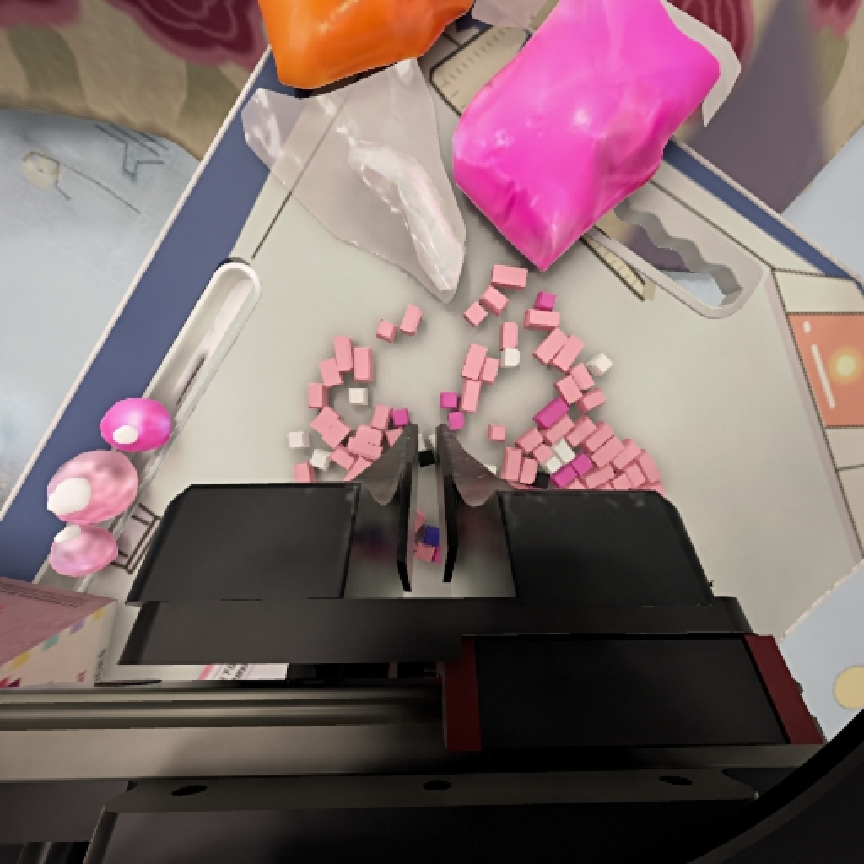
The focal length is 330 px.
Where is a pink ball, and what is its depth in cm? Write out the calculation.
Position in the image: (90, 552)
Edge pixels: (80, 525), (85, 575)
Size in pixels = √((85 - 80)² + (575 - 525)²) = 50 px
Real size ≈ 2.4 cm
Depth = focal length · real size / size in pixels = 330 · 2.4 / 50 = 15.8 cm
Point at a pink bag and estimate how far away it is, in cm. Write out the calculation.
Position in the image: (598, 107)
Edge pixels: (479, 208), (685, 13)
Size in pixels = √((685 - 479)² + (208 - 13)²) = 284 px
Real size ≈ 12.4 cm
Depth = focal length · real size / size in pixels = 330 · 12.4 / 284 = 14.4 cm
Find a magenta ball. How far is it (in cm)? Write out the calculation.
Position in the image: (149, 419)
Edge pixels: (135, 398), (135, 450)
Size in pixels = 450 - 398 = 52 px
Real size ≈ 2.5 cm
Depth = focal length · real size / size in pixels = 330 · 2.5 / 52 = 15.9 cm
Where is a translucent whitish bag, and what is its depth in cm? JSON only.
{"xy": [383, 186], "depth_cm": 14.4}
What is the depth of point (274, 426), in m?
0.171
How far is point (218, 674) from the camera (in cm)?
17.6
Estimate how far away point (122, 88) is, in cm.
36.6
